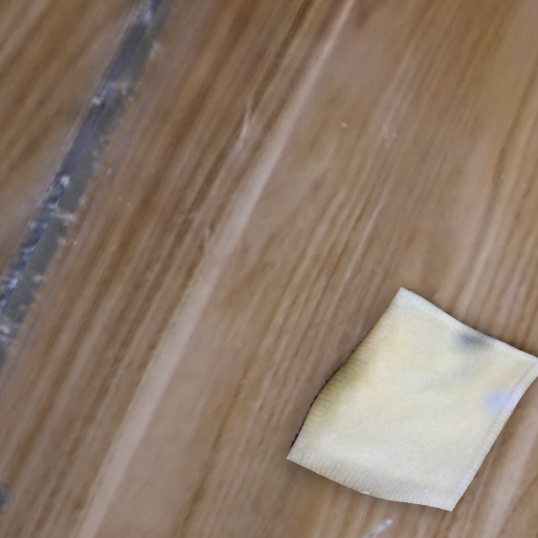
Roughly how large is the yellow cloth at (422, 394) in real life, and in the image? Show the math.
True size ~ 9.8 cm
Opposite edges: (360, 491), (467, 326)
Apparent size = sqrt((467 - 360)**2 + (491 - 326)**2) = 197 px
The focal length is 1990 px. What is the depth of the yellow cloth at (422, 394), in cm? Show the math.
Depth = focal length * true size / apparent size = 1990 * 9.8 / 197 = 99.0 cm
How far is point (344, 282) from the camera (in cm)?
97.7
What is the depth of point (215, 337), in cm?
96.5
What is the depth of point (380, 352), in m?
0.953
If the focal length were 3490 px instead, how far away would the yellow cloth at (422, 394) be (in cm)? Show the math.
Depth = focal length * true size / apparent size = 3490 * 9.8 / 197 = 173.6 cm
